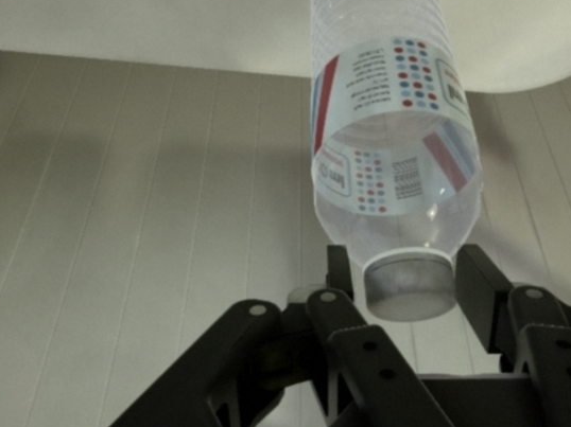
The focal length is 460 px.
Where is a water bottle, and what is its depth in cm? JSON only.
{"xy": [387, 189], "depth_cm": 14.4}
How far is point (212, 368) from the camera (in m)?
0.094
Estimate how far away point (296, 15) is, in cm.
27.1
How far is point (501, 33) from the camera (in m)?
0.285
